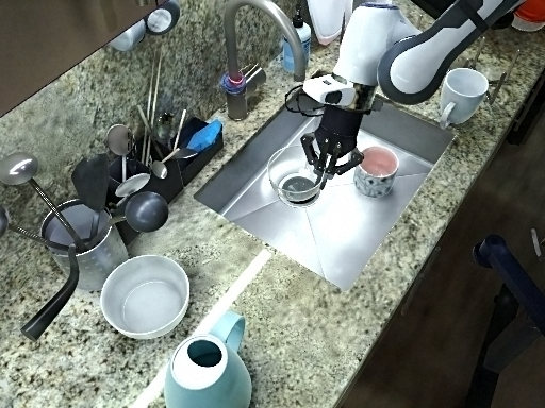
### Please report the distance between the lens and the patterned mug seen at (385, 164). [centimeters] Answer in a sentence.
I'd estimate 130.3 cm.

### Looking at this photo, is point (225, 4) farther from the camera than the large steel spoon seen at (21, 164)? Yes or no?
Yes

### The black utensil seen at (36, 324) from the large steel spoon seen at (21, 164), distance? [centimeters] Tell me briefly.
Around 23.9 cm, point to point.

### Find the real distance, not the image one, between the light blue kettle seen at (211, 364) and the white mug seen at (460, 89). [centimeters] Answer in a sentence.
That's roughly 84.6 cm.

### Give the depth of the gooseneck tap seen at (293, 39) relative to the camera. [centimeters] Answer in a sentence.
I'd estimate 92.2 cm.

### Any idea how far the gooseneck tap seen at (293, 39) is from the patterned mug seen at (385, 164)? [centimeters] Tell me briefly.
Straight line: 49.6 cm.

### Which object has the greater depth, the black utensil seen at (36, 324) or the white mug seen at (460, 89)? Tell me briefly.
Probably the white mug.

